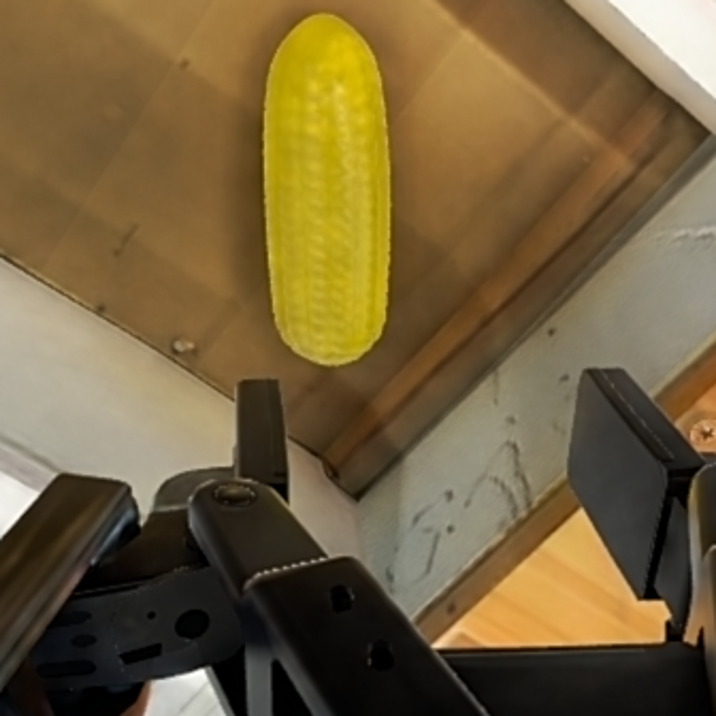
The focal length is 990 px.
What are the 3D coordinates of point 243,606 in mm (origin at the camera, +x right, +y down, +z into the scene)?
(-12, 26, 101)

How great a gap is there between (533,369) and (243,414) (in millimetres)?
155

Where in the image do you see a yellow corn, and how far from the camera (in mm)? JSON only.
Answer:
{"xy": [335, 150], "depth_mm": 256}

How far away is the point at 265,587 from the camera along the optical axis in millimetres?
96

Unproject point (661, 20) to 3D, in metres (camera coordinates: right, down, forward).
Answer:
(0.055, -0.061, 0.199)

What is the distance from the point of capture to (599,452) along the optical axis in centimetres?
15.8

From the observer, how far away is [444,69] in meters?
0.28

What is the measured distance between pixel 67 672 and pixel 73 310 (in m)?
0.20

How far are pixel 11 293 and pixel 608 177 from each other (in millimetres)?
170

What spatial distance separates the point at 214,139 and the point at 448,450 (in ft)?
0.37

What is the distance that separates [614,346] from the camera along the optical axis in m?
0.26

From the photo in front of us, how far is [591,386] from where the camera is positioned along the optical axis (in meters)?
0.16

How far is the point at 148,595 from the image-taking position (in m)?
0.11

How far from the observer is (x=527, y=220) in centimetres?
30.0

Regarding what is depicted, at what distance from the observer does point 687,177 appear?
0.924 ft
